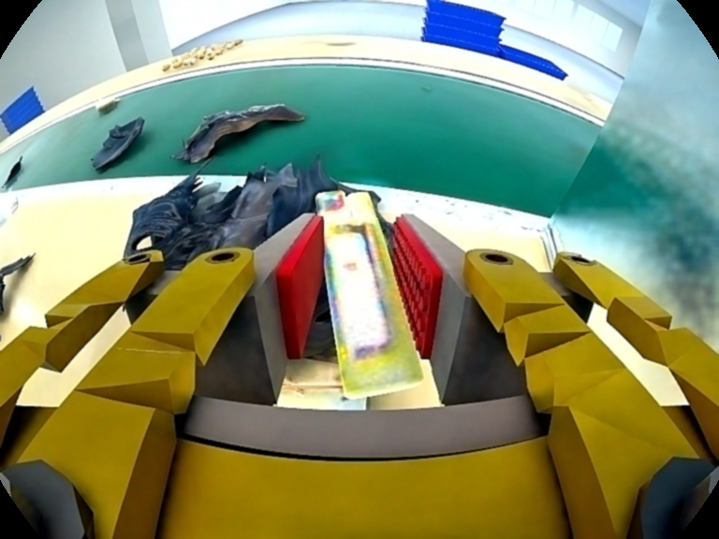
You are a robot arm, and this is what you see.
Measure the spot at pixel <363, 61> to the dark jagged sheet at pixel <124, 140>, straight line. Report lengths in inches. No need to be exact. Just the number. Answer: 20
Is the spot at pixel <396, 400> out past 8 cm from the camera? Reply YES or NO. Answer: YES
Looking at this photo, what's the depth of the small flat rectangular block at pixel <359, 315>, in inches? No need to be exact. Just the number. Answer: 4
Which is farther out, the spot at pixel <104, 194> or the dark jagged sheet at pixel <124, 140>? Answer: dark jagged sheet at pixel <124, 140>
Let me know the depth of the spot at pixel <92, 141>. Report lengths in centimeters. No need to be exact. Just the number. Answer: 39
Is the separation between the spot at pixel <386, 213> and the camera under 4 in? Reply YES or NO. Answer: NO
